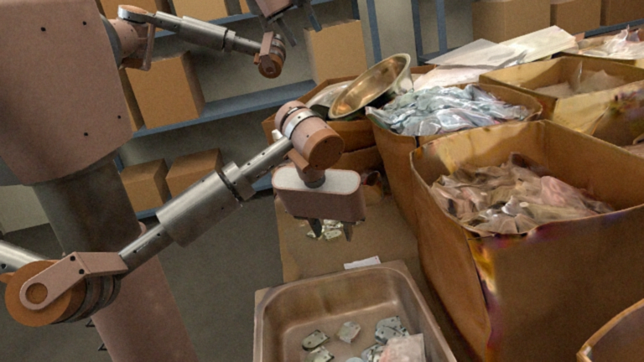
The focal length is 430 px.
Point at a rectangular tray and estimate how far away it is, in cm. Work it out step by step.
Pixel: (320, 308)
Edges: (255, 310), (431, 310)
Size in pixels = 431 - 255 = 176 px
Physical size ≈ 27.9 cm
Depth = focal length × physical size / size in pixels = 430 × 27.9 / 176 = 68.2 cm
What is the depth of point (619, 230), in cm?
45.7
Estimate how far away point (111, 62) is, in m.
0.889
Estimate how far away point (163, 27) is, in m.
1.131
